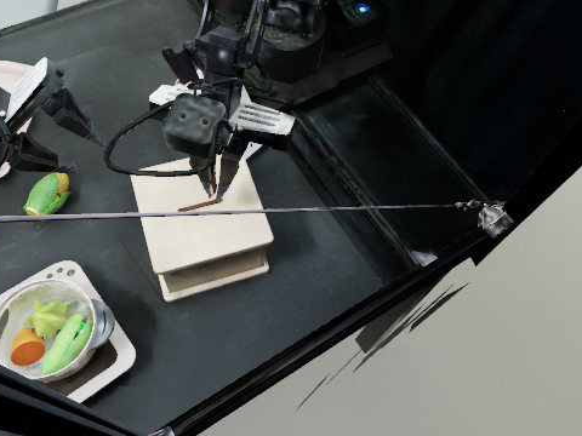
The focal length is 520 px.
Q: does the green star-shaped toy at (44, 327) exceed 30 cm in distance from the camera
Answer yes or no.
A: Yes.
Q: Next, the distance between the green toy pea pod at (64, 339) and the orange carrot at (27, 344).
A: Roughly 4.3 cm.
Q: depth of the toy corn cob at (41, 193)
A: Roughly 72.9 cm.
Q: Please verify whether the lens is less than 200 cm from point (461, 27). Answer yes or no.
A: Yes.
